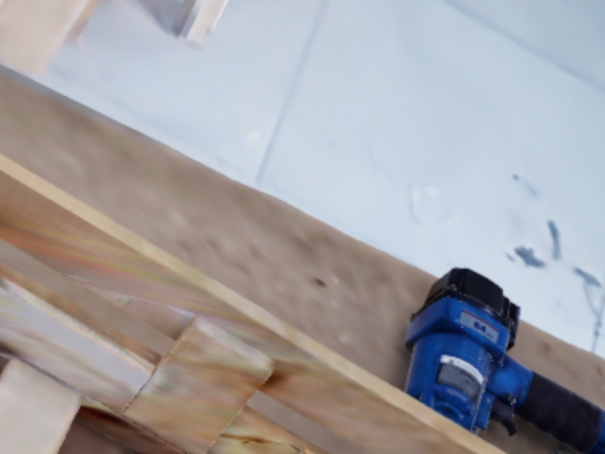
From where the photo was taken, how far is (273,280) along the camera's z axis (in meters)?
2.410

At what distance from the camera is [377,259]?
249.5 centimetres

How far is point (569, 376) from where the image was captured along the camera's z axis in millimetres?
2526

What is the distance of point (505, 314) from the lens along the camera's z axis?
2433 mm

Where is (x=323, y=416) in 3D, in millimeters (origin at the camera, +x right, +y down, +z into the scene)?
(18, 167, 2112)

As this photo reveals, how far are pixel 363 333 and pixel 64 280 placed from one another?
32.6 cm

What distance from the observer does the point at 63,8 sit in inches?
138.72

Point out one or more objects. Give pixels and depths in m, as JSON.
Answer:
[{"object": "blue nail gun", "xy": [454, 344], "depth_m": 2.363}]

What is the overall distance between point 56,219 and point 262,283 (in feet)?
1.319

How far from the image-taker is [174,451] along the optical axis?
7.146 feet

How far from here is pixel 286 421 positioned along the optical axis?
231.1 cm

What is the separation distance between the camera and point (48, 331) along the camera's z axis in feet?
6.938

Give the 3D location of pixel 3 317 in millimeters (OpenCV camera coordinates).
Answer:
(-265, 80, 2120)

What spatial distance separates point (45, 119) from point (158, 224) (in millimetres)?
156
